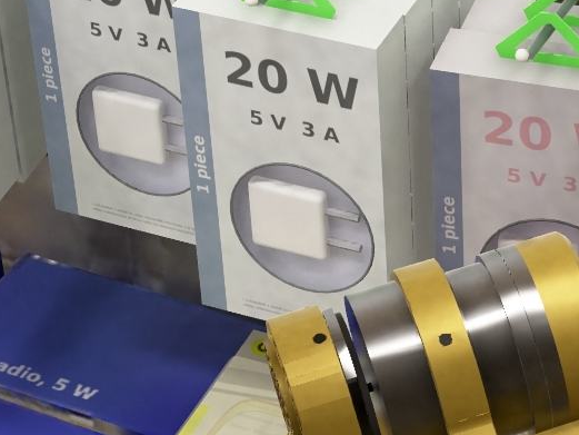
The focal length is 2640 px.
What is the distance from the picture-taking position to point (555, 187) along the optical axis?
1139 millimetres

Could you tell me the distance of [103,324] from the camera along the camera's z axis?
147.4 cm

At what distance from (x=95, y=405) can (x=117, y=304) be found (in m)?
0.085

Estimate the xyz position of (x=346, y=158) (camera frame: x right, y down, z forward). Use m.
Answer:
(0.025, -0.025, 1.142)

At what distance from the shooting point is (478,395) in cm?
83.6

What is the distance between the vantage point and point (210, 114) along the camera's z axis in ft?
3.810

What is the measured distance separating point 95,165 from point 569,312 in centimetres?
49.0

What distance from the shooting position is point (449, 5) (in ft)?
3.838

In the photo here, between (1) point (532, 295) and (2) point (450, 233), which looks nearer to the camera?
(1) point (532, 295)

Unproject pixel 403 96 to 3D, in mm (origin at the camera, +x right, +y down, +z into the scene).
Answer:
(50, -52, 1142)

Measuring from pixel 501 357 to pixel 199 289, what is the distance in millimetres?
682

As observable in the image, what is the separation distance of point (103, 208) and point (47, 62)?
85 millimetres

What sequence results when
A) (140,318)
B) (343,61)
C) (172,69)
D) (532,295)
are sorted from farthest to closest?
(140,318), (172,69), (343,61), (532,295)

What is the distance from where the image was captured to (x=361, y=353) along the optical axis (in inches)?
34.26

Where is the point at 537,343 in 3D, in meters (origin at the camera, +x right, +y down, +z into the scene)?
(0.079, 0.040, 0.839)

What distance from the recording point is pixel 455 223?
1169mm

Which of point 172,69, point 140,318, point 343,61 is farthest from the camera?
point 140,318

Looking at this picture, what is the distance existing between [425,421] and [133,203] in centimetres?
47.5

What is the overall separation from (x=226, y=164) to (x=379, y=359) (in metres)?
0.349

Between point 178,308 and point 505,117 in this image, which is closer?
point 505,117

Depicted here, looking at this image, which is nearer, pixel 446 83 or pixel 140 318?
pixel 446 83

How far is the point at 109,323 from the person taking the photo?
147.4 centimetres

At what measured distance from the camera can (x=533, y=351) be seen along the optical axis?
2.754 feet
